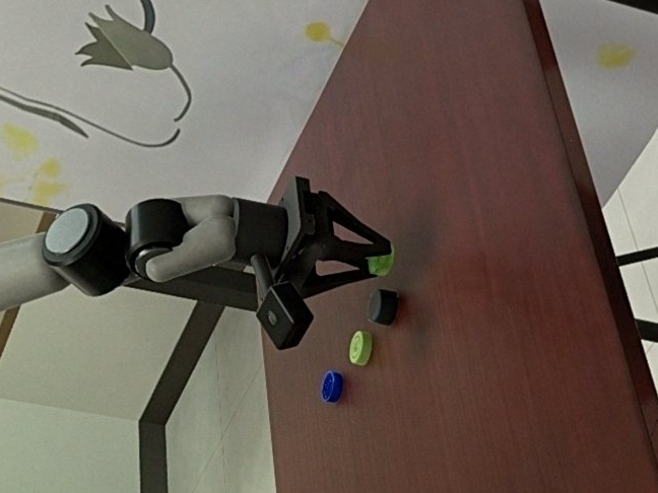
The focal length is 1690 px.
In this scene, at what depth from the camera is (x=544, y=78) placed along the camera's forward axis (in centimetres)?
134.4

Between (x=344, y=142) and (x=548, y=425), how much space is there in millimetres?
612

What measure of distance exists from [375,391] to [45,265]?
0.321 m

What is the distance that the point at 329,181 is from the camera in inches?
70.38

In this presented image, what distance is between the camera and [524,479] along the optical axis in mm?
1240

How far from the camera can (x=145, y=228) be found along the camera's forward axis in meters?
1.433

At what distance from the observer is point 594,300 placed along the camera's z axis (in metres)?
1.194

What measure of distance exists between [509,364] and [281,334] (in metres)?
0.206

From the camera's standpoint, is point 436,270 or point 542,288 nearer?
point 542,288

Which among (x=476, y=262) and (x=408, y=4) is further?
(x=408, y=4)

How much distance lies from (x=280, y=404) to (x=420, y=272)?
0.347m

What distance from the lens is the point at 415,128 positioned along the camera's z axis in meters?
1.585

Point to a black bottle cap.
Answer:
(388,299)

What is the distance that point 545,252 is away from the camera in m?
1.281

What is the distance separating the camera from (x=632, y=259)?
1.735 meters

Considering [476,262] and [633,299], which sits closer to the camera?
[476,262]

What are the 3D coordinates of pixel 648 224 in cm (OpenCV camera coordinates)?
(49.7, -3.4, 262.4)

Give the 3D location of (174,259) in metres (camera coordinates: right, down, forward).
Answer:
(-0.130, 0.011, 1.428)
